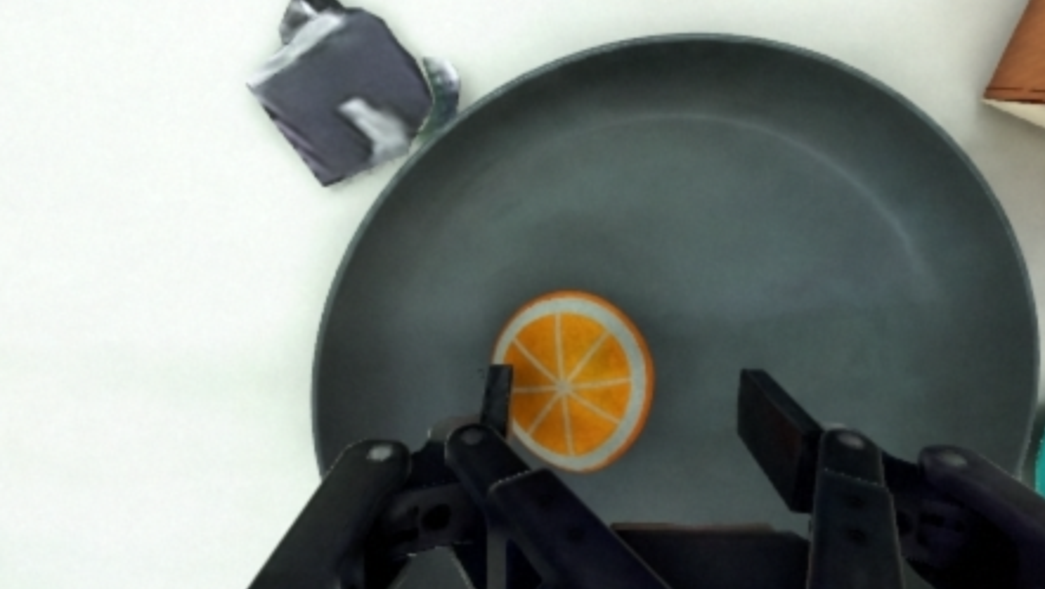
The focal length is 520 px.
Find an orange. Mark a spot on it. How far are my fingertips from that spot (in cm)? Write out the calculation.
Where the fingertips would meet: at (622, 385), depth ≈ 16.7 cm
Orange: at (561, 353), depth ≈ 16.3 cm
Ahead = object depth - fingertip depth = 16.3 - 16.7 = -0.4 cm
Right of the fingertips ≈ -1.9 cm
Down from the fingertips ≈ -1.1 cm
Straight-line distance = √(ahead² + right² + down²) = √((-0.4)² + (-1.9)² + (-1.1)²) = 2.2 cm
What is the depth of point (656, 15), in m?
0.191
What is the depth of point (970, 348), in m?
0.195
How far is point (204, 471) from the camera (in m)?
0.211
